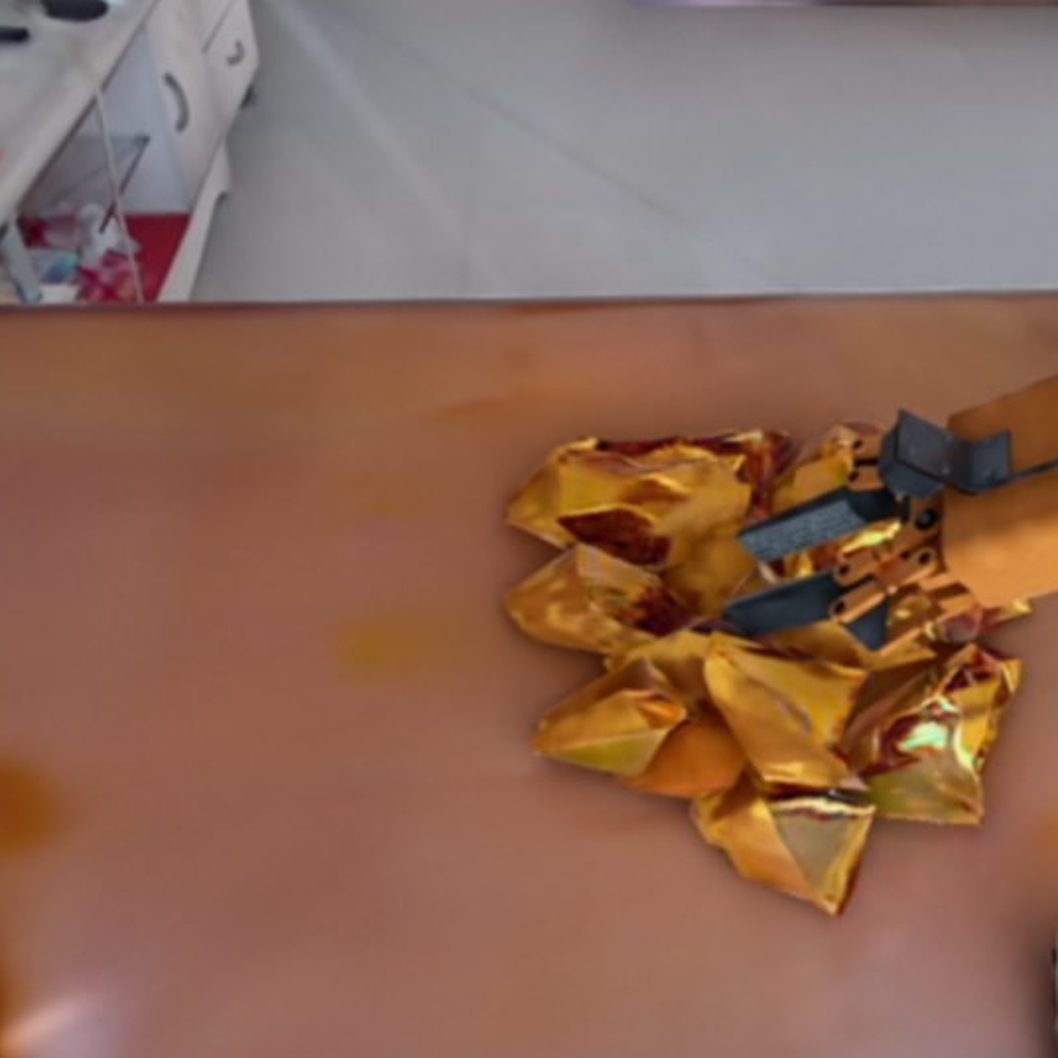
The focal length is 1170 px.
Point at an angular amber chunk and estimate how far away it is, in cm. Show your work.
Location: (605, 726)
Edge pixels: (575, 762), (659, 673)
Size in pixels = √((659 − 575)² + (762 − 673)²) = 122 px
Physical size ≈ 5.5 cm
Depth = focal length × physical size ÷ size in pixels = 1170 × 5.5 ÷ 122 = 52.7 cm
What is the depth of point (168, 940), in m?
0.467
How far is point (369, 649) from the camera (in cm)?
58.7
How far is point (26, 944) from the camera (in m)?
0.462
